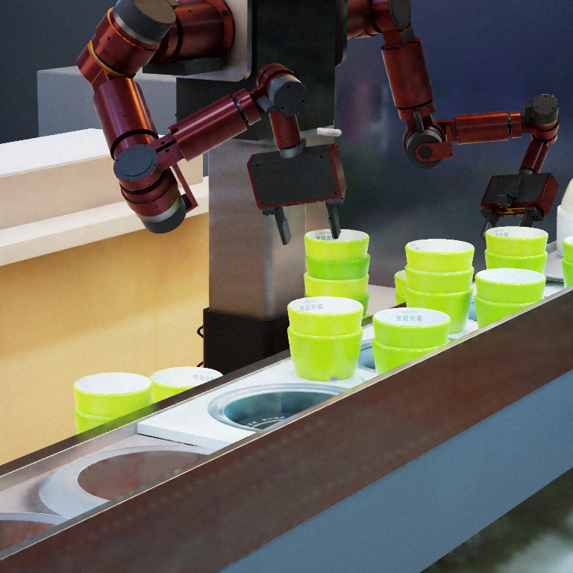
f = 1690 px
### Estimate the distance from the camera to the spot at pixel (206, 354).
Approximately 3.35 m

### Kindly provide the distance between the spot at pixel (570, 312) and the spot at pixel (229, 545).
Approximately 0.95 m

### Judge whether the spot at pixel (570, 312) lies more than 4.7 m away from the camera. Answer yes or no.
No

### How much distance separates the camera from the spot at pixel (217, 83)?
Approximately 3.15 m

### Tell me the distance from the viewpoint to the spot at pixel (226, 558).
Approximately 1.88 m

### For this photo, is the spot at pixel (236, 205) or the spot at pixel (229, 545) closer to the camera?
The spot at pixel (229, 545)

